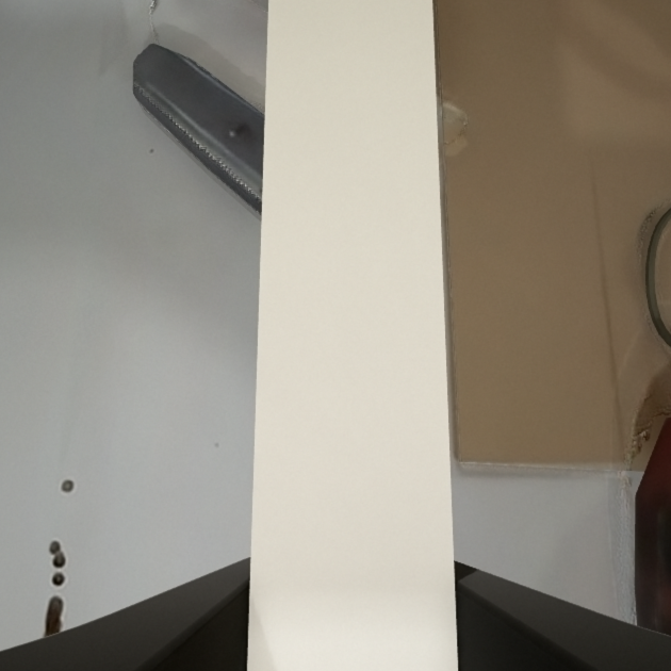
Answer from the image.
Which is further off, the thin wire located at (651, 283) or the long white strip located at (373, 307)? the thin wire
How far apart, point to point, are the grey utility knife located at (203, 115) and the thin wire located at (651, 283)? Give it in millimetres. 196 mm
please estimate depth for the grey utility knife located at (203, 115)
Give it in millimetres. 245 mm
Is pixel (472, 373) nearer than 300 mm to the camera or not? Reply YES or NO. YES
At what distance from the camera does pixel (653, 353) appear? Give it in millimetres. 234 mm
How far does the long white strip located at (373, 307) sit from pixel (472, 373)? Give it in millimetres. 188 mm
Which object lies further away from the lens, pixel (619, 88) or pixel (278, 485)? pixel (619, 88)
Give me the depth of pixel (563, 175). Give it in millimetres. 252 mm
